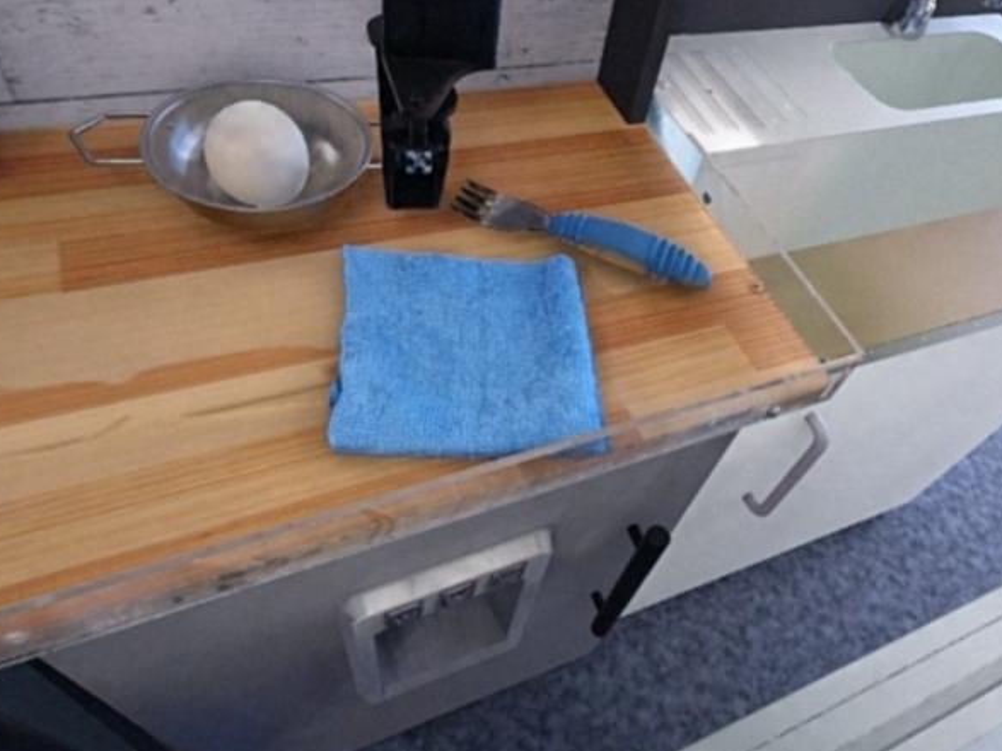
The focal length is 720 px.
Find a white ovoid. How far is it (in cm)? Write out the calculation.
Position in the image: (246, 132)
Opposite edges: (205, 153), (307, 153)
Apparent size = 307 - 205 = 102 px
Real size ~ 4.4 cm
Depth = focal length * real size / apparent size = 720 * 4.4 / 102 = 31.1 cm
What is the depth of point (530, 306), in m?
0.329
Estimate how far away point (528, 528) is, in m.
0.390
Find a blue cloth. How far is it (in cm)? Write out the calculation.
Position in the image: (436, 366)
Opposite edges: (341, 349), (595, 361)
Apparent size = sqrt((595 - 341)**2 + (361 - 349)**2) = 254 px
Real size ~ 10.6 cm
Depth = focal length * real size / apparent size = 720 * 10.6 / 254 = 30.0 cm
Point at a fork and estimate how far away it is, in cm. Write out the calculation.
Position in the image: (582, 232)
Opposite edges: (471, 198), (709, 273)
Apparent size = sqrt((709 - 471)**2 + (273 - 198)**2) = 250 px
Real size ~ 12.7 cm
Depth = focal length * real size / apparent size = 720 * 12.7 / 250 = 36.6 cm
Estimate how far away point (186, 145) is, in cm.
34.4
